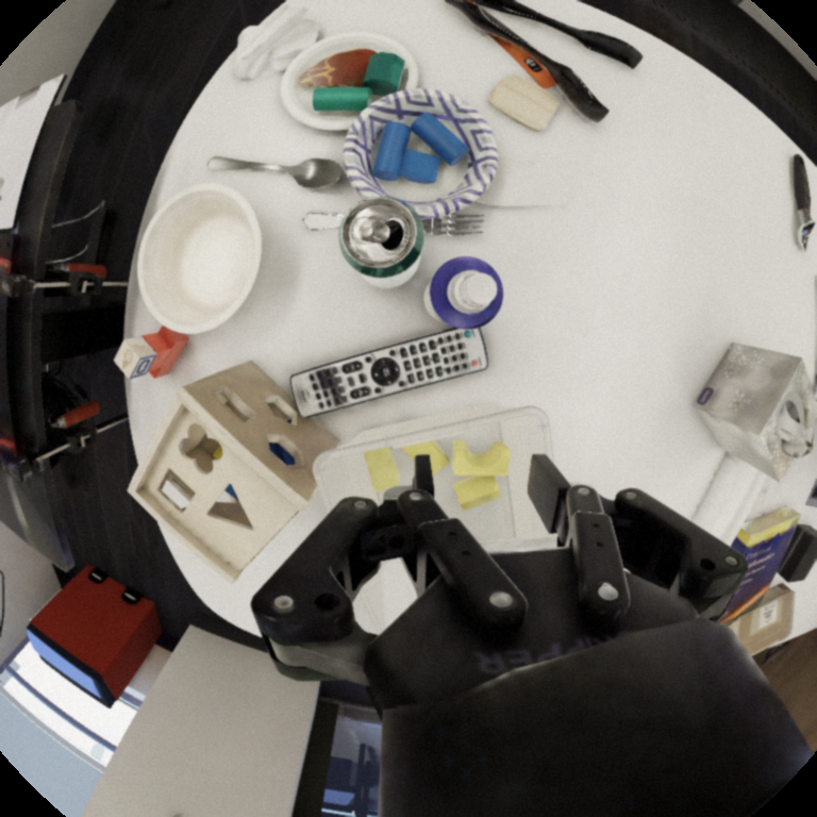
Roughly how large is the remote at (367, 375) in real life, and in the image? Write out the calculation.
Actual span ≈ 20.5 cm
Edges: (293, 396), (485, 344)
Apparent span = sqrt((485 - 293)^2 + (396 - 344)^2) = 199 px
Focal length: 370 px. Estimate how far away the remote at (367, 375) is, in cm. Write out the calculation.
Distance from the camera = focal length * actual span / apparent span = 370 * 20.5 / 199 = 38.1 cm
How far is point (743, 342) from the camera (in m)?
0.367
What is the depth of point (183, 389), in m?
0.251
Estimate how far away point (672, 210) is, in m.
0.327
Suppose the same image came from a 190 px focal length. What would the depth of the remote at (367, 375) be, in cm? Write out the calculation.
Distance from the camera = focal length * actual span / apparent span = 190 * 20.5 / 199 = 19.6 cm
